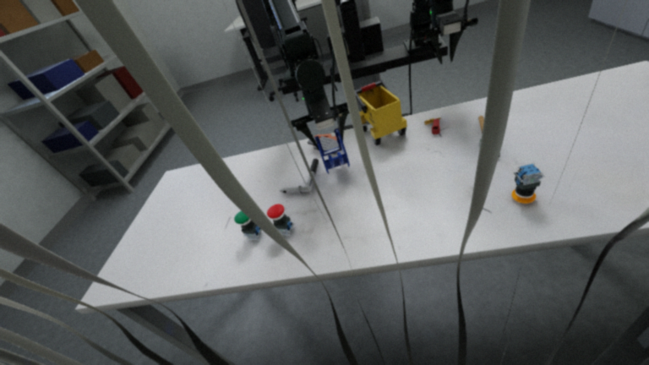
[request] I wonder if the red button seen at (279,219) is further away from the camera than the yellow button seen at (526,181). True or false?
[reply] True
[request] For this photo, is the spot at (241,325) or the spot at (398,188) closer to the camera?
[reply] The spot at (398,188)
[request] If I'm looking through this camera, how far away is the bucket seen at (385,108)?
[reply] 30.4 inches
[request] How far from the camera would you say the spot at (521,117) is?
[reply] 30.6 inches
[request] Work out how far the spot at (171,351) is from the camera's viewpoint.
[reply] 53.6 inches
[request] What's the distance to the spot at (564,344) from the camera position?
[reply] 39.2 inches
